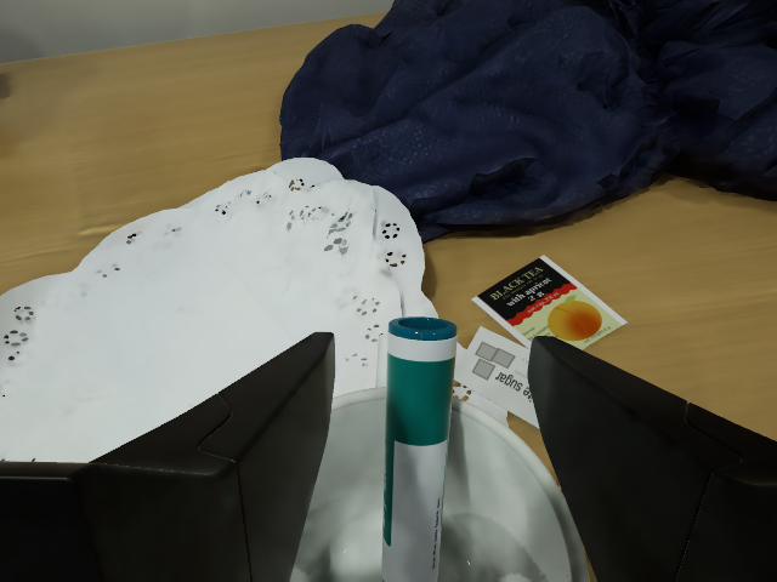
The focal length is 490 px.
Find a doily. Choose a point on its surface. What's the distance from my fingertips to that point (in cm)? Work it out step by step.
Where the fingertips would meet: pixel (431, 358), depth ~ 10.5 cm
Doily: pixel (387, 201), depth ~ 29.2 cm
Forward = object depth - fingertip depth = 29.2 - 10.5 = 18.7 cm
Right of the fingertips ~ -1.0 cm
Down from the fingertips ~ -6.7 cm
Distance = sqrt(forward**2 + right**2 + down**2) = sqrt(18.7**2 + (-1.0)**2 + (-6.7)**2) = 19.9 cm
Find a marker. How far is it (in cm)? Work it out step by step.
Location: (412, 394)
Opposite edges: (384, 448), (447, 450)
Apparent size = sqrt((447 - 384)**2 + (450 - 448)**2) = 63 px
Actual size ~ 1.8 cm
Distance from the camera = focal length * actual size / apparent size = 490 * 1.8 / 63 = 14.0 cm
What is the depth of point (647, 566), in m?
0.064
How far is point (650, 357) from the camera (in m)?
0.255
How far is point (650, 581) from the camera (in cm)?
6.4
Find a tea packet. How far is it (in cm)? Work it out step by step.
Location: (526, 307)
Opposite edges: (508, 276), (589, 345)
Apparent size = sqrt((589 - 508)**2 + (345 - 276)**2) = 106 px
Actual size ~ 6.3 cm
Distance from the camera = focal length * actual size / apparent size = 490 * 6.3 / 106 = 29.1 cm
